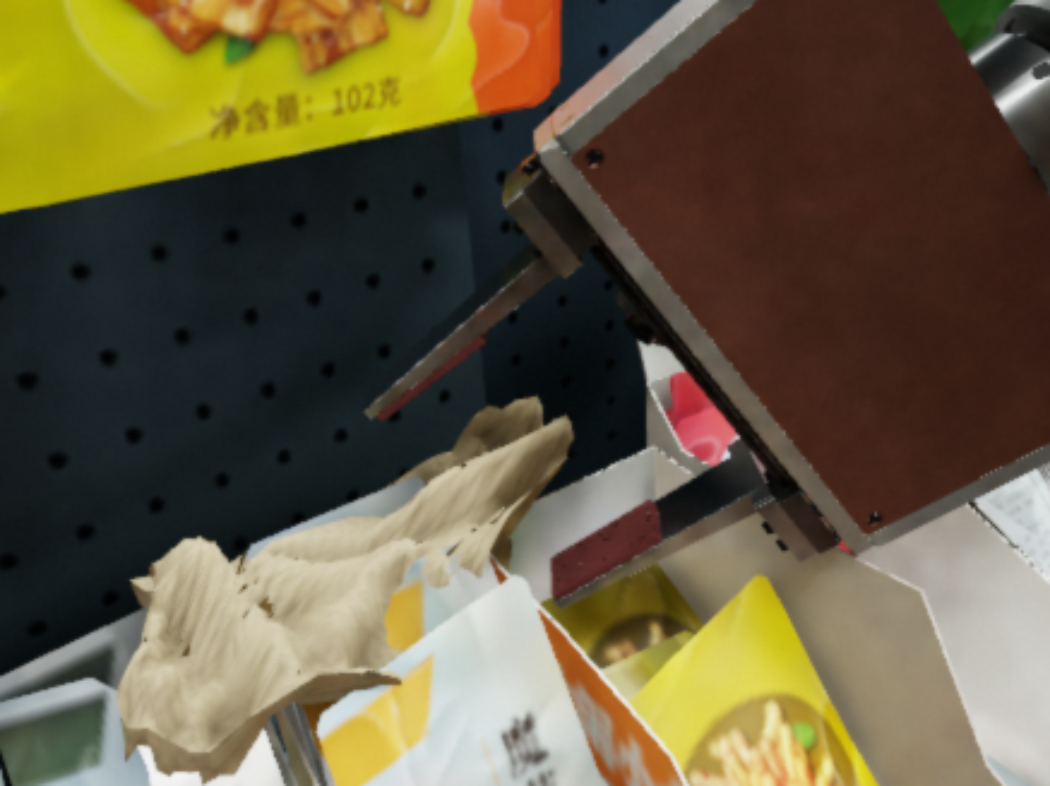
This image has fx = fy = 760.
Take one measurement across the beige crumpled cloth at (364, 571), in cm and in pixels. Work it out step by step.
True size ≈ 14.9 cm
Edges: (117, 708), (566, 460)
Size in the image = sqrt((566 - 117)^2 + (708 - 460)^2) = 513 px
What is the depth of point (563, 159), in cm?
18.2
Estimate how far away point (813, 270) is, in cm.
18.7
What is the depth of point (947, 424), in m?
0.201
